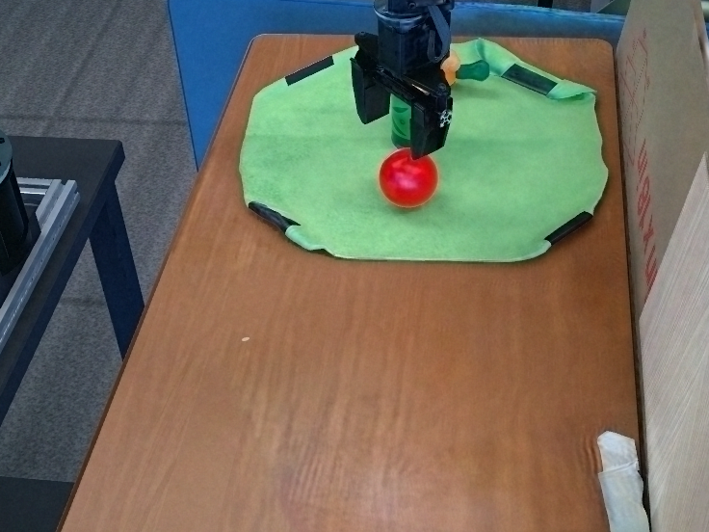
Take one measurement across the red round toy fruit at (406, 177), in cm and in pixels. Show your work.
Physical span ~ 4.5 cm
Edges: (380, 166), (435, 190)
Apparent span = sqrt((435 - 380)**2 + (190 - 166)**2) = 60 px
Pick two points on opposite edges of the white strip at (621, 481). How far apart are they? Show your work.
Physical span ~ 2.5 cm
Edges: (601, 486), (641, 478)
Apparent span = sqrt((641 - 601)**2 + (486 - 478)**2) = 41 px
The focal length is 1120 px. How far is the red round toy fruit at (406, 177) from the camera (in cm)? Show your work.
Depth = focal length * physical span / apparent span = 1120 * 4.5 / 60 = 84.0 cm
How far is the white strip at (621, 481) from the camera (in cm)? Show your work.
Depth = focal length * physical span / apparent span = 1120 * 2.5 / 41 = 68.3 cm
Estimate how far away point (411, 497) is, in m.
0.668
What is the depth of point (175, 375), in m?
0.751
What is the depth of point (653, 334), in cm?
70.9
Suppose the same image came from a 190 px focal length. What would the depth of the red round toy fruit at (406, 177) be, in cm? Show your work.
Depth = focal length * physical span / apparent span = 190 * 4.5 / 60 = 14.2 cm
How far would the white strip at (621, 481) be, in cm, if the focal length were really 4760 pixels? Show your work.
Depth = focal length * physical span / apparent span = 4760 * 2.5 / 41 = 290.2 cm
